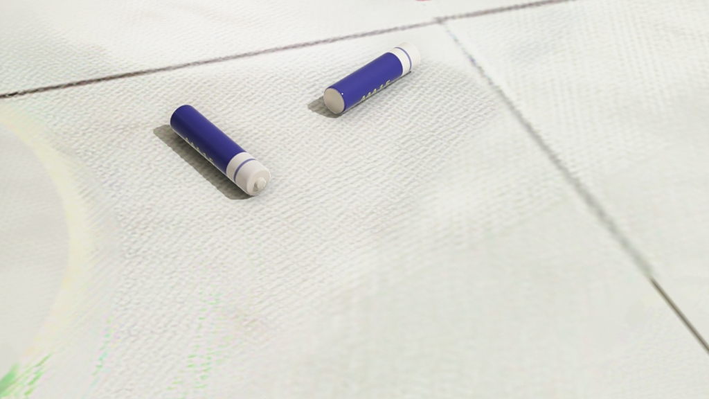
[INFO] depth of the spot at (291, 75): 52.5 cm.
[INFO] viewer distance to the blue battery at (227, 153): 47.1 cm.
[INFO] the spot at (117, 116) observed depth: 49.8 cm.
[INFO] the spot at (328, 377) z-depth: 41.2 cm.
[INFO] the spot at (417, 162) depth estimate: 49.2 cm.
